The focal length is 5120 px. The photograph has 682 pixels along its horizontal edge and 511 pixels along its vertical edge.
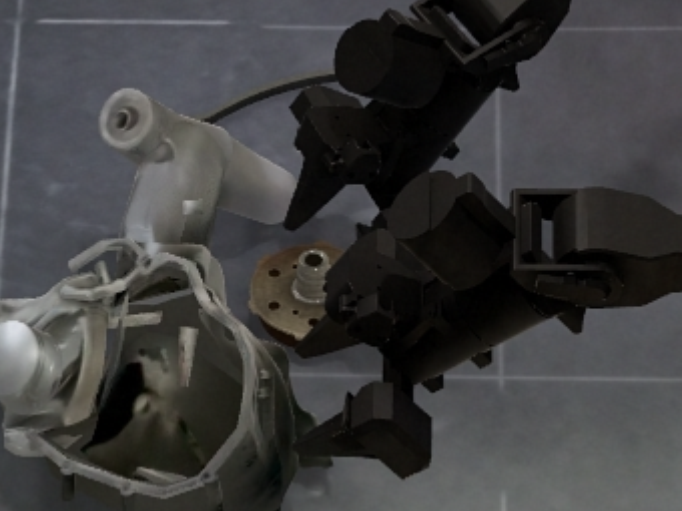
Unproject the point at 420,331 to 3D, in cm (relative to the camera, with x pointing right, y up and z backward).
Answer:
(5.3, -5.1, -341.8)

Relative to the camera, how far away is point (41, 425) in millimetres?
3772

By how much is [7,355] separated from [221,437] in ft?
0.556

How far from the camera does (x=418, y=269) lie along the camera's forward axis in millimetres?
3514

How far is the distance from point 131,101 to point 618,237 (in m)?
0.634

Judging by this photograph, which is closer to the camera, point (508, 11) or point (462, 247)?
point (462, 247)

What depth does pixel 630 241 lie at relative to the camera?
11.040 feet

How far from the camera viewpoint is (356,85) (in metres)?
3.769

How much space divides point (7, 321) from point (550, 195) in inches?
23.44

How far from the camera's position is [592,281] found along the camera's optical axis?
3359mm

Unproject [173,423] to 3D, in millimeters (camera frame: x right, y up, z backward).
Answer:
(-124, -124, -3776)

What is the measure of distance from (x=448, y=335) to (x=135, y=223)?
1.604ft

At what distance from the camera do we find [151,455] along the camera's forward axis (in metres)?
3.769

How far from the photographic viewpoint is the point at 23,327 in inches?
148.56

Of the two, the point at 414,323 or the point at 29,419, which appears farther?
the point at 29,419

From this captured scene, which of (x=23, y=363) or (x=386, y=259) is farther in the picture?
(x=23, y=363)

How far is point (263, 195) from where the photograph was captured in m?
3.973
